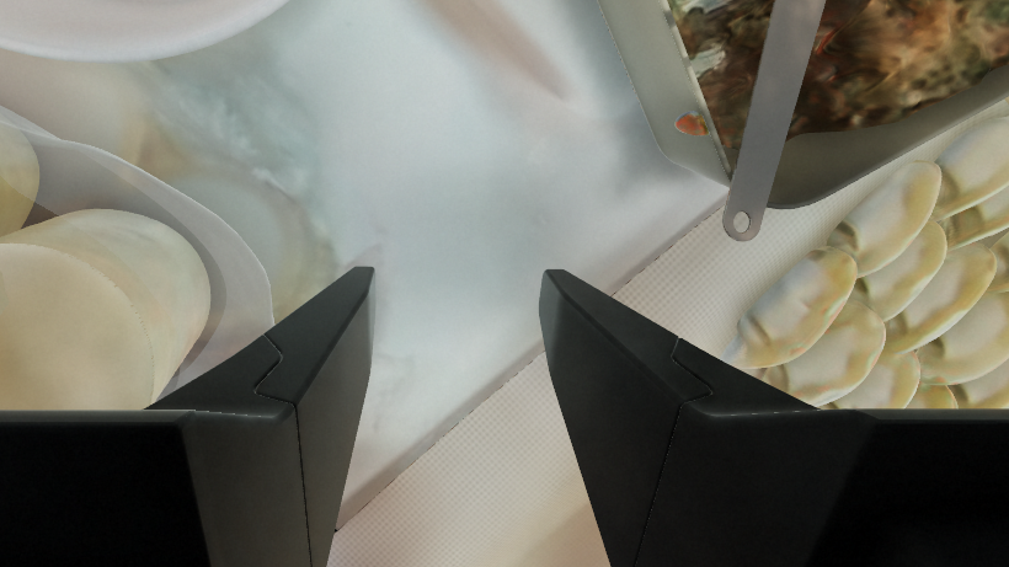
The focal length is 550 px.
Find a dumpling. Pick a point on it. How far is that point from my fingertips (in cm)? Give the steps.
Where the fingertips would meet: pixel (458, 293), depth ≈ 11.4 cm
Dumpling: pixel (886, 204), depth ≈ 22.5 cm
Forward = object depth - fingertip depth = 22.5 - 11.4 = 11.1 cm
Right of the fingertips ≈ 17.5 cm
Down from the fingertips ≈ -2.5 cm
Straight-line distance = √(forward² + right² + down²) = √(11.1² + 17.5² + (-2.5)²) = 20.9 cm
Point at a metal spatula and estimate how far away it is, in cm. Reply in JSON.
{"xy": [790, 63], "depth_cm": 17.6}
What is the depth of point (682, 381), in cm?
6.8
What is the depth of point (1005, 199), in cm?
23.4
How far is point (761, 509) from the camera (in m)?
0.052
